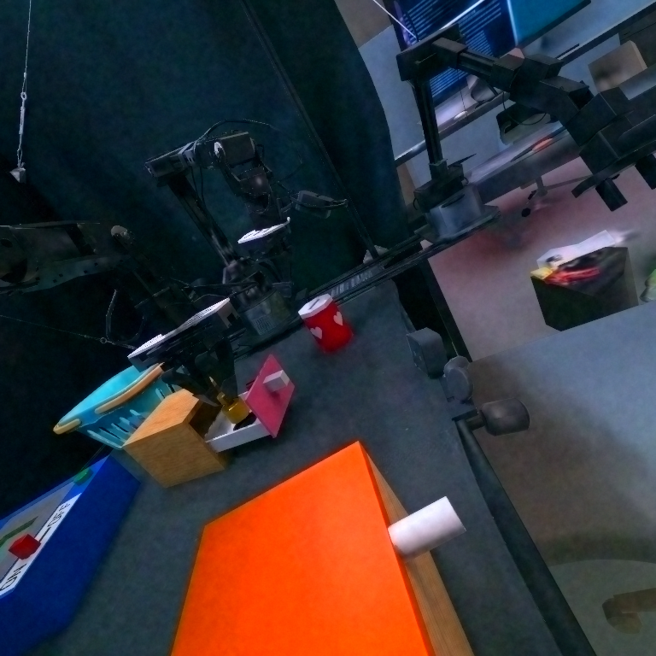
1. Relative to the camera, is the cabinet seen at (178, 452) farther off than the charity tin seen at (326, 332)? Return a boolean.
False
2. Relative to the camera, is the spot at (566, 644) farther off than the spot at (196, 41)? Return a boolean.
False
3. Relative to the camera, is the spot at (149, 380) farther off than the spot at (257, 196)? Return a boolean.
True
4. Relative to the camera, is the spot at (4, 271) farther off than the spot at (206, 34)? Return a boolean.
False
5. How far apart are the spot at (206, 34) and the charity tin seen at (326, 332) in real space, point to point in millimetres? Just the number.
753
